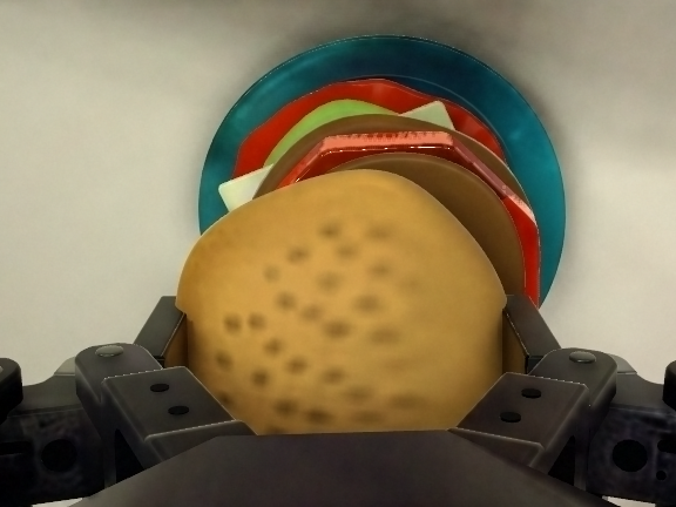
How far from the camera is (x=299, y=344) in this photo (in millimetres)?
177

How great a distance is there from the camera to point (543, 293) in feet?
0.86

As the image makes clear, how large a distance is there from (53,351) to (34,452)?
5.71 inches

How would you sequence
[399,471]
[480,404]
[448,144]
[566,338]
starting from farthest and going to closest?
[566,338]
[448,144]
[480,404]
[399,471]

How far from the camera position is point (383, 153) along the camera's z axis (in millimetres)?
208

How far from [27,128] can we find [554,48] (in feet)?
0.48

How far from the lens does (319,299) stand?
17.7 centimetres

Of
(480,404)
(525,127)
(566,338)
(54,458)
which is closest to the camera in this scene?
(480,404)

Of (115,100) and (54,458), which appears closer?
(54,458)

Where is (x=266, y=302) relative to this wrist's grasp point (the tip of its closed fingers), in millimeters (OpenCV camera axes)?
(-15, -9, -28)

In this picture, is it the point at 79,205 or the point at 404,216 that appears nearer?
the point at 404,216

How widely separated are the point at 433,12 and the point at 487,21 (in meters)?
0.01

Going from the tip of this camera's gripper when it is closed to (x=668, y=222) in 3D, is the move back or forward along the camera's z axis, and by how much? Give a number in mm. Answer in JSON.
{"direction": "forward", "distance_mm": 60}

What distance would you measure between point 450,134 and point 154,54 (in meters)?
0.09

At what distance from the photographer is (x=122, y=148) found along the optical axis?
272 mm

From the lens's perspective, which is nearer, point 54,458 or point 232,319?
point 54,458

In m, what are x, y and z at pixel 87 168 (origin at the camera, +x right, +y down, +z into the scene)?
(-0.071, -0.024, 0.274)

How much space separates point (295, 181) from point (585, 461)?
0.318 feet

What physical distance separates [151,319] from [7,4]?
0.13m

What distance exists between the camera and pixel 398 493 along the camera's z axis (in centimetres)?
6.3

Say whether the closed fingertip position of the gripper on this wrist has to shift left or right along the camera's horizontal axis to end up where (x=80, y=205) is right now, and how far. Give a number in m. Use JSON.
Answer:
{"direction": "left", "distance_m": 0.075}

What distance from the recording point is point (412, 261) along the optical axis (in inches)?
7.03

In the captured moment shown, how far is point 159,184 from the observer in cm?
27.4

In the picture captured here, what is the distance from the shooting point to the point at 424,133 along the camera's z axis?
21.5 cm

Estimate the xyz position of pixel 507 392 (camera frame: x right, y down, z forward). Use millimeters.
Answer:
(22, 18, 128)

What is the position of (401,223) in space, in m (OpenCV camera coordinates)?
(0.012, -0.006, 0.180)

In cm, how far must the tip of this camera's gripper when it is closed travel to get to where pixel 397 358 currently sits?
3.0
